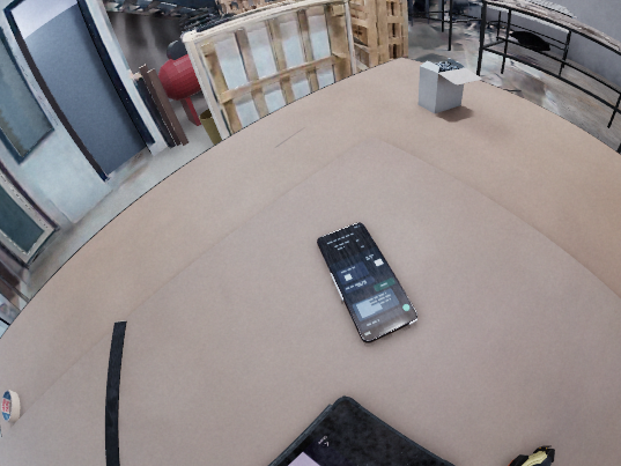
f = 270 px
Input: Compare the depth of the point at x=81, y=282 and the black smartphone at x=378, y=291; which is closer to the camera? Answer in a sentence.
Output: The closer one is the black smartphone at x=378, y=291.
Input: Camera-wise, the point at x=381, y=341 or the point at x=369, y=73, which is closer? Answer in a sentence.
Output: It's the point at x=381, y=341.
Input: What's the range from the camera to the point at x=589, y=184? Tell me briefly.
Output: Around 0.386 metres.
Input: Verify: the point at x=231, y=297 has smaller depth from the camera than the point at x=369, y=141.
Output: yes
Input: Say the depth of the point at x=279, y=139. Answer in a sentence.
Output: That's 0.630 metres.
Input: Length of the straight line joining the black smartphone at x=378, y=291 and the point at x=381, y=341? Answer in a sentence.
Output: They're about 0.064 metres apart.
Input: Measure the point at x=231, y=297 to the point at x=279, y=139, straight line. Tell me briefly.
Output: approx 0.411 metres
